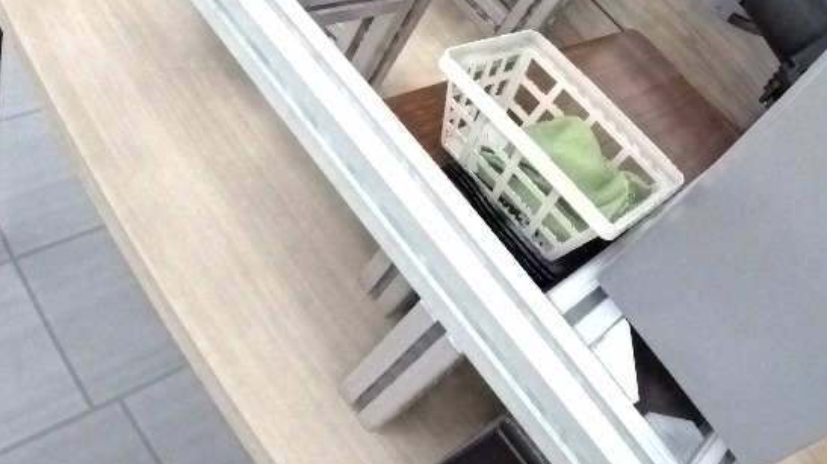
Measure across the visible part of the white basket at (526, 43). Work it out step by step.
Real span ≈ 14.7 cm
Edge pixels: (458, 46), (626, 229)
Span in pixels = √((626 − 458)² + (229 − 46)²) = 248 px
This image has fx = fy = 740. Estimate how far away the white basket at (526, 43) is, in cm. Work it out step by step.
Distance from the camera = focal length × real span ÷ span in pixels = 740 × 14.7 ÷ 248 = 43.9 cm
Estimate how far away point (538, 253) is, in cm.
43.2
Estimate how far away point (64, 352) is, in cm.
112.5
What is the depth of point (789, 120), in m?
0.294
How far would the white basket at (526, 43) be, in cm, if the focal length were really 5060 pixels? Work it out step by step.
Distance from the camera = focal length × real span ÷ span in pixels = 5060 × 14.7 ÷ 248 = 299.9 cm
